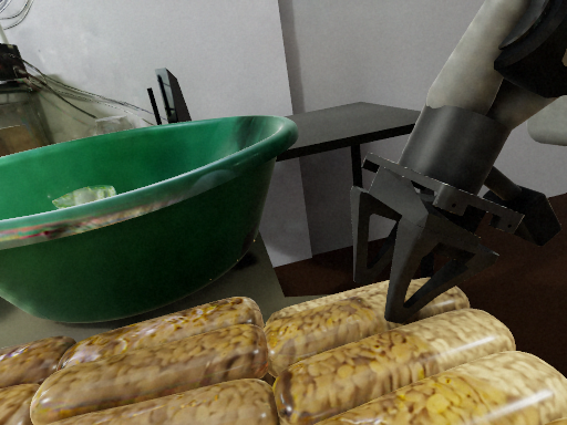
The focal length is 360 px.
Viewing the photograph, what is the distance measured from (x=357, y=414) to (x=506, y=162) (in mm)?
2067

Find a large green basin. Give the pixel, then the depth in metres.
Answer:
(212, 220), 0.382 metres

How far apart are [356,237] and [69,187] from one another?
576 mm

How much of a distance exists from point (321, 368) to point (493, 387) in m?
0.093

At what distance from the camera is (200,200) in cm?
35.3

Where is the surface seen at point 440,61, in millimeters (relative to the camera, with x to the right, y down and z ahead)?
(701, -677, 1624)

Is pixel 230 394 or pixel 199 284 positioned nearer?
pixel 230 394

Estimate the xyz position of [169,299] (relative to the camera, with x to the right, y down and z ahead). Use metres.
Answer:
(-0.128, 0.098, 0.409)

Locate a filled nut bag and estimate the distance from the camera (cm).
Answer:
[440, 340], 22.8 cm

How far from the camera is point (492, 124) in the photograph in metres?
0.218

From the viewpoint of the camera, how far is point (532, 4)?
0.183 metres

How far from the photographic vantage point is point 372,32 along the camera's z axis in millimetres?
1517

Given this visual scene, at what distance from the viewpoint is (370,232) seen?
1.855 m

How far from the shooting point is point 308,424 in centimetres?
20.0

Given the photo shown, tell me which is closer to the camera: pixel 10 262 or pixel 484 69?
pixel 484 69

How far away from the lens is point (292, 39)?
4.783 ft

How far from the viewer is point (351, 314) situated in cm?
26.3

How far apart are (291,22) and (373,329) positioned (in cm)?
144.7

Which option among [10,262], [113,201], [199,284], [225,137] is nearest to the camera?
[113,201]
